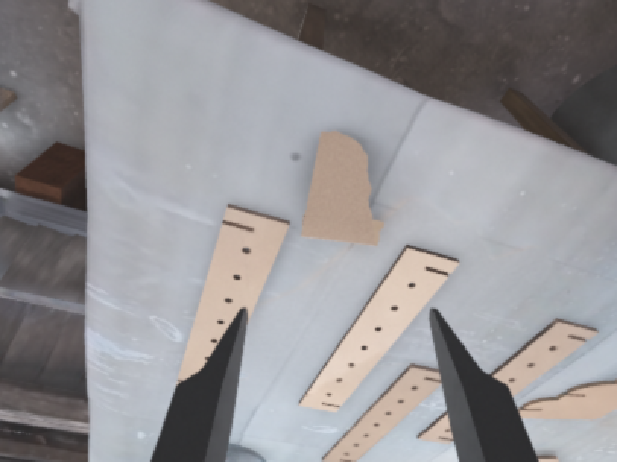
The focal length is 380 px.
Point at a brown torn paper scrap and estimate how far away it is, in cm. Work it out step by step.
Position in the image: (348, 221)
Edges: (341, 241), (353, 139)
Size in the image = √((353 − 341)² + (241 − 139)²) = 103 px
Physical size ≈ 4.8 cm
Distance from the camera = focal length × physical size / size in the image = 380 × 4.8 / 103 = 17.7 cm
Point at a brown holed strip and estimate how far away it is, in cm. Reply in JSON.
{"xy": [523, 363], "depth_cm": 28.2}
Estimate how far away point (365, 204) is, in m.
0.17
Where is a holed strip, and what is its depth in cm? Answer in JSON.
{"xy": [332, 382], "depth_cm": 29.9}
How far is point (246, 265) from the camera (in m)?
0.22
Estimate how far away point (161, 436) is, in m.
0.09
